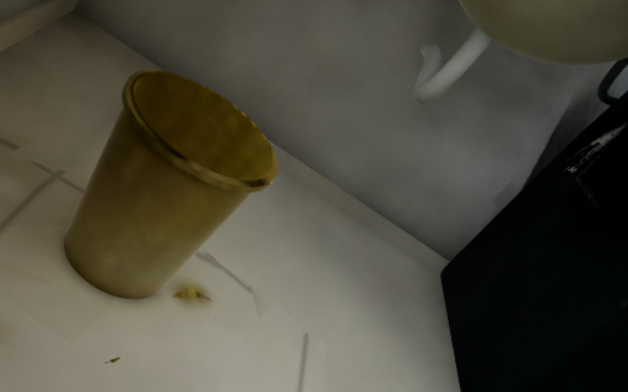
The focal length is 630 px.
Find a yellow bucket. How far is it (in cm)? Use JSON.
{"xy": [146, 161], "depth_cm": 83.0}
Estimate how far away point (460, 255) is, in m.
1.725
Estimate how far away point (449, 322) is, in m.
1.576
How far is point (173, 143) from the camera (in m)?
1.044
